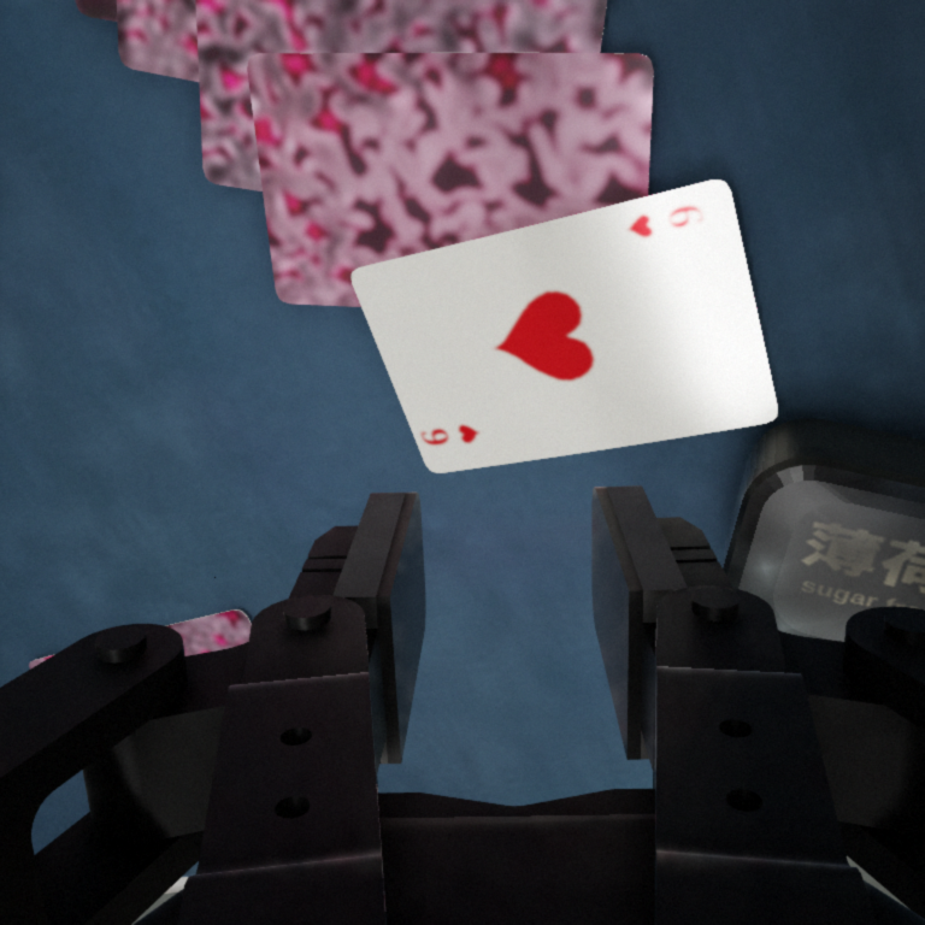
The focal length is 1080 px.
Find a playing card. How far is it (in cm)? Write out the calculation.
Location: (594, 354)
Endpoints: (393, 387), (753, 297)
Span in pixels = sqrt((753 - 393)^2 + (387 - 297)^2) = 371 px
Actual span: about 8.6 cm
Distance from the camera = focal length * actual span / span in pixels = 1080 * 8.6 / 371 = 25.0 cm
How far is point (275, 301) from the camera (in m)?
0.261
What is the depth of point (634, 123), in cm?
21.7
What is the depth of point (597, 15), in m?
0.210
